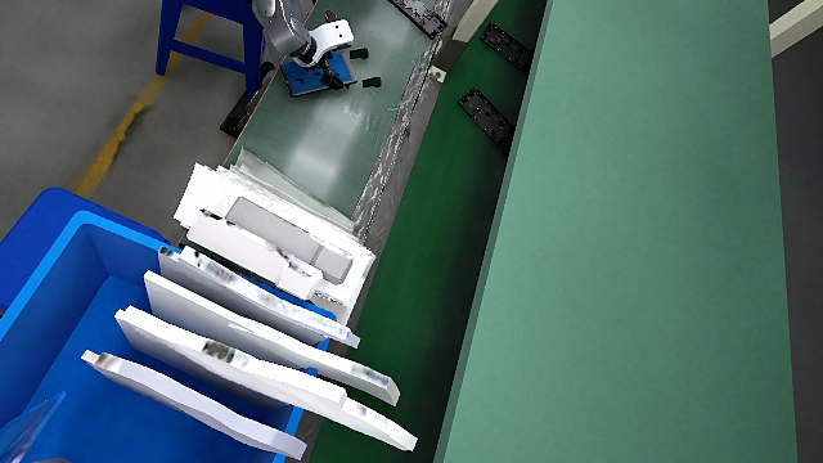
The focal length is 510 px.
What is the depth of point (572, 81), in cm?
67.7
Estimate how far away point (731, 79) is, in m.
0.835
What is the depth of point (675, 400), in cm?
55.8
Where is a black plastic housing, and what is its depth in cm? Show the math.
Pixel: (475, 112)
Edge pixels: (466, 93), (509, 138)
Apparent size = sqrt((509 - 466)^2 + (138 - 93)^2) = 62 px
Physical size ≈ 15.2 cm
Distance from the camera = focal length * physical size / apparent size = 510 * 15.2 / 62 = 125.0 cm
